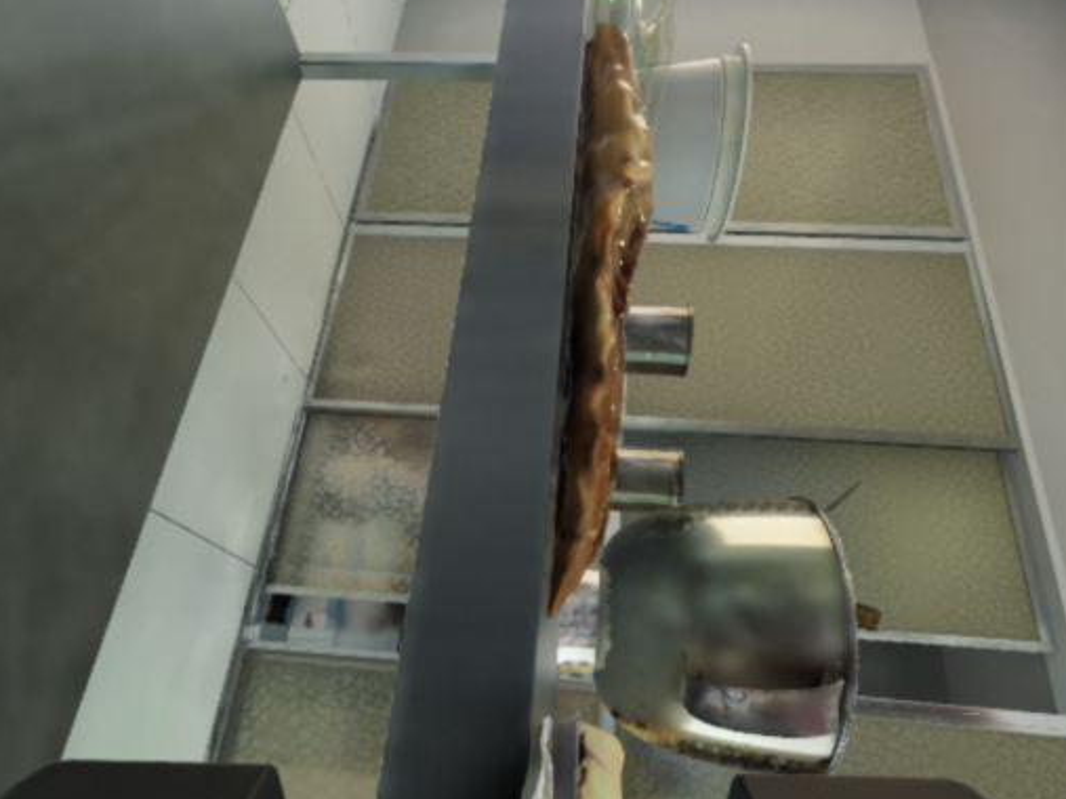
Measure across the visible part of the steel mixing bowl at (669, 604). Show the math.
True size ≈ 18.8 cm
Opposite edges: (703, 761), (712, 502)
Apparent size = √((712 - 703)² + (761 - 502)²) = 259 px
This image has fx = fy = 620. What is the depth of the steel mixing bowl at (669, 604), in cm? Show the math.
Depth = focal length × true size / apparent size = 620 × 18.8 / 259 = 45.0 cm
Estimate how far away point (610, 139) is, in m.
0.254
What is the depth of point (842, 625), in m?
0.399
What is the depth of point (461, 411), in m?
0.205
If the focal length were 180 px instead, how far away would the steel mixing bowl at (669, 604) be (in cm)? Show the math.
Depth = focal length × true size / apparent size = 180 × 18.8 / 259 = 13.1 cm
